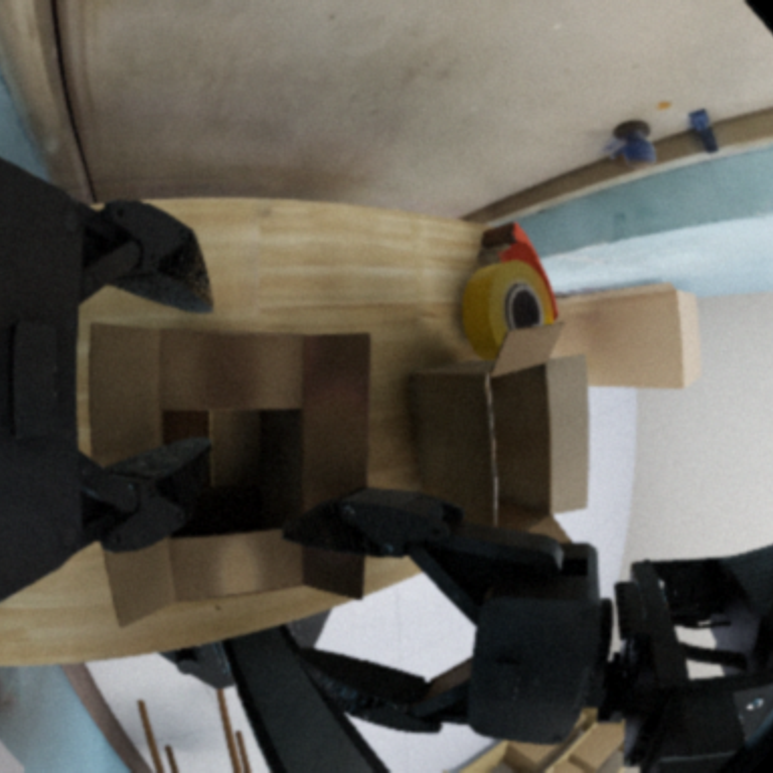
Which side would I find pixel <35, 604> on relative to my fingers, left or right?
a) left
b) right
a
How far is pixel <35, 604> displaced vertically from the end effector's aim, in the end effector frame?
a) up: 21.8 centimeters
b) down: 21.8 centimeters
b
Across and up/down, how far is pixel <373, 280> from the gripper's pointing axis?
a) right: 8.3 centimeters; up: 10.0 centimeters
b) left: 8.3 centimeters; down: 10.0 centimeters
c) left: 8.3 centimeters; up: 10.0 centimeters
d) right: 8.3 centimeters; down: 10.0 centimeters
a
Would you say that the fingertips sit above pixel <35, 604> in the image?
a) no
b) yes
b
